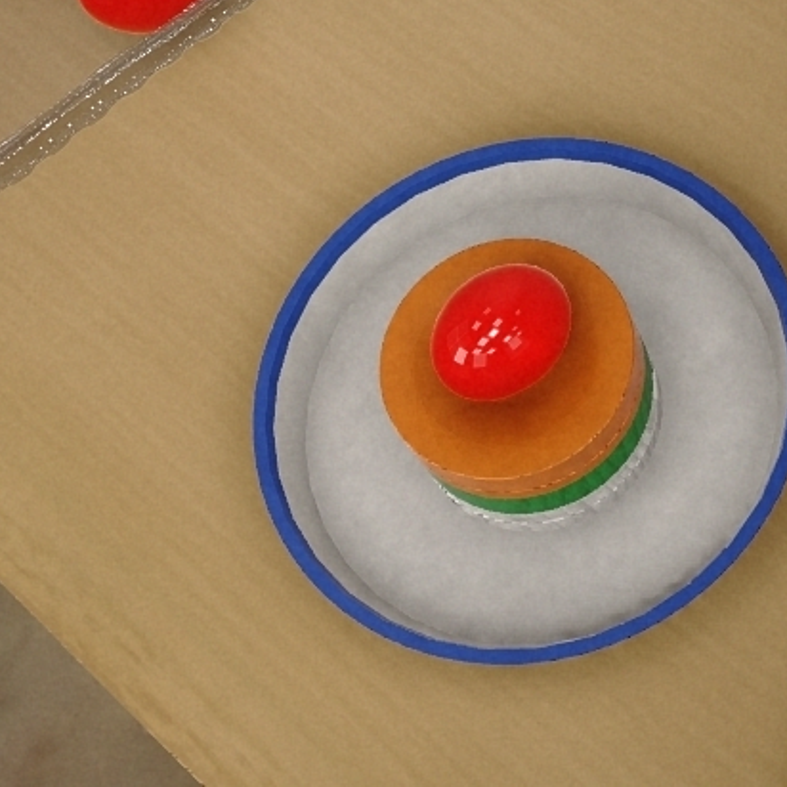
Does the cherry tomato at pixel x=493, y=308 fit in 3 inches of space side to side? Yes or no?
Yes

